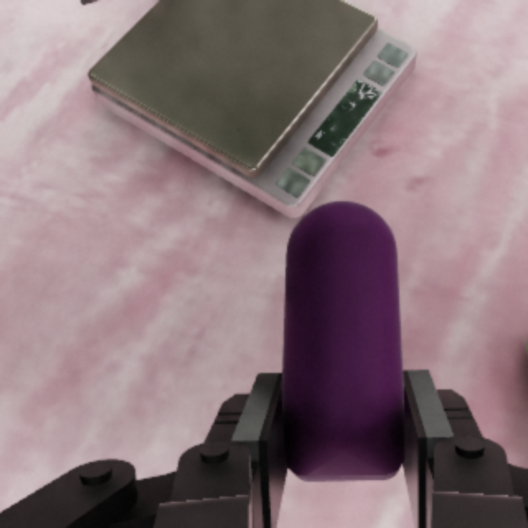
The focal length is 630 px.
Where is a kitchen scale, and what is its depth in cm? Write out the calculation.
Position in the image: (291, 80)
Edges: (150, 8), (362, 135)
Span in pixels = sqrt((362 - 150)^2 + (135 - 8)^2) = 247 px
Real span: about 11.8 cm
Depth = focal length * real span / span in pixels = 630 * 11.8 / 247 = 30.1 cm
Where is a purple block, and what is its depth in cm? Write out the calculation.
Position in the image: (362, 284)
Edges: (343, 201), (343, 481)
Span in pixels = 481 - 201 = 280 px
Real span: about 6.2 cm
Depth = focal length * real span / span in pixels = 630 * 6.2 / 280 = 13.9 cm
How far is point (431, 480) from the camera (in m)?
0.110
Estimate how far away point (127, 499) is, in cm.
10.0
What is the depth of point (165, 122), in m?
0.270
